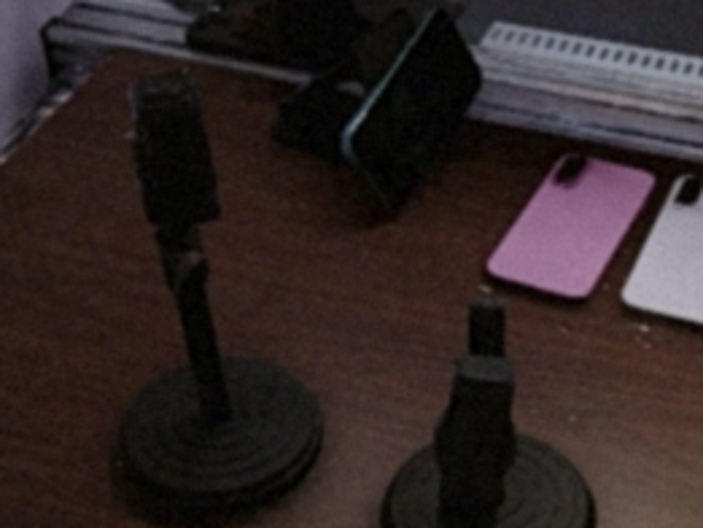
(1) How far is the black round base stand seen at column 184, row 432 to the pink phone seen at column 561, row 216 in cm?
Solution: 30.3 cm
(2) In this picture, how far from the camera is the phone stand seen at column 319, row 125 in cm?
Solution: 104.6 cm
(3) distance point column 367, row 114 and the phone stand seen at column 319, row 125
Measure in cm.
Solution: 10.3 cm
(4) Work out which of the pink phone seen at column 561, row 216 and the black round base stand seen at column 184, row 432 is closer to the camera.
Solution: the black round base stand
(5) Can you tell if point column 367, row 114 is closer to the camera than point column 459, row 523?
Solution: no
